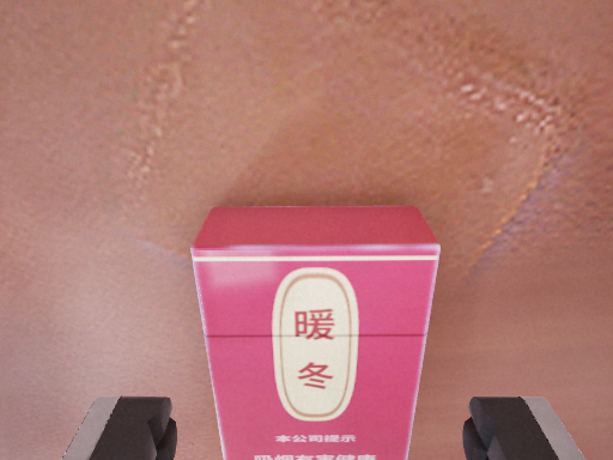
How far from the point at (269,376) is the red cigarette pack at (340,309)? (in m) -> 0.028 meters.
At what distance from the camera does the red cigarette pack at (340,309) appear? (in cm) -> 9.8 centimeters.
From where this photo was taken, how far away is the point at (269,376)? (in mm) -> 107 millimeters.
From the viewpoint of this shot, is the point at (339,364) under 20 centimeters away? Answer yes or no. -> Yes.
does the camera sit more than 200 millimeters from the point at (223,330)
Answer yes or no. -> No.
